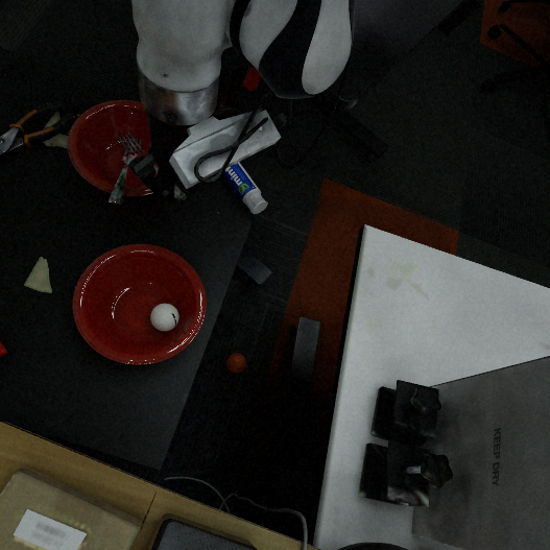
**Question:** Which is closest to the camera between the small brown cardboard box near (46, 525) and the red bowl near (126, 334)?
**Answer:** small brown cardboard box

**Question:** Which is closest to the camera between the point at (367, 138) and the black clamp near (407, 478)?
**Answer:** black clamp near (407, 478)

**Question:** Which is closest to the camera between the blue toothpaste tube near (246, 188) and the point at (285, 463)?
**Answer:** blue toothpaste tube near (246, 188)

**Question:** Which is closest to the camera between the pliers near (7, 145) and the point at (301, 178)?
**Answer:** pliers near (7, 145)

